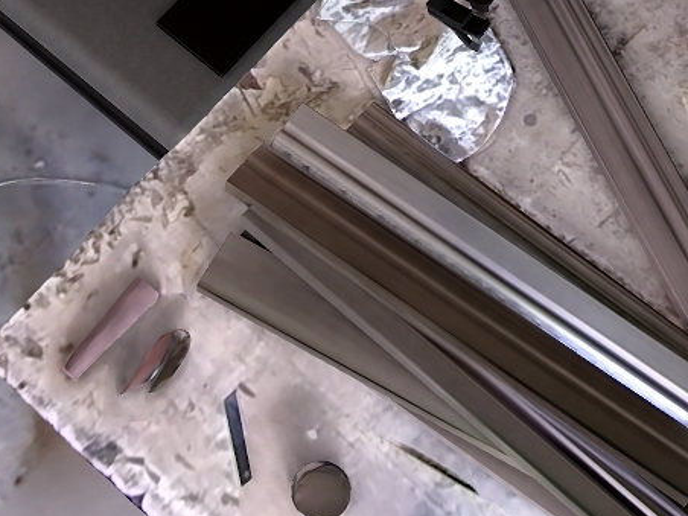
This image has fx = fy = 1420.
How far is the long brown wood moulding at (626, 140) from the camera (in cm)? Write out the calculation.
Physical span ≈ 7.4 cm
Edge pixels: (595, 158), (652, 127)
Apparent span = √((652 - 595)² + (158 - 127)²) = 65 px
Distance = focal length · physical span / apparent span = 1420 · 7.4 / 65 = 161.7 cm
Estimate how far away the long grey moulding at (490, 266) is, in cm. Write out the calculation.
Physical span ≈ 6.0 cm
Edge pixels: (478, 286), (509, 240)
Apparent span = √((509 - 478)² + (286 - 240)²) = 55 px
Distance = focal length · physical span / apparent span = 1420 · 6.0 / 55 = 154.9 cm
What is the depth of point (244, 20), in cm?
234.7
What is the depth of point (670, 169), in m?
1.579
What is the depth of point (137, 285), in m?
1.573
